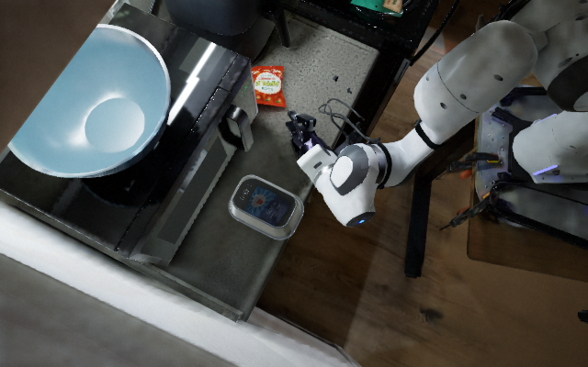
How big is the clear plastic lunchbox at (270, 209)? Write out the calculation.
Physical span ≈ 19.3 cm
Edges: (233, 191), (298, 223)
Span in the image = √((298 - 233)² + (223 - 191)²) = 72 px
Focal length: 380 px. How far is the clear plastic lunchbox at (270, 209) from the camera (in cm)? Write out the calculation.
Distance = focal length × physical span / span in the image = 380 × 19.3 / 72 = 101.9 cm
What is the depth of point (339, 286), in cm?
181.8
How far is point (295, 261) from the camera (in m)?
1.84
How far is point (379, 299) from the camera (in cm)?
180.7
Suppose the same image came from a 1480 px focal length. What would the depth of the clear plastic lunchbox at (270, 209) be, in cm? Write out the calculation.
Distance = focal length × physical span / span in the image = 1480 × 19.3 / 72 = 396.7 cm
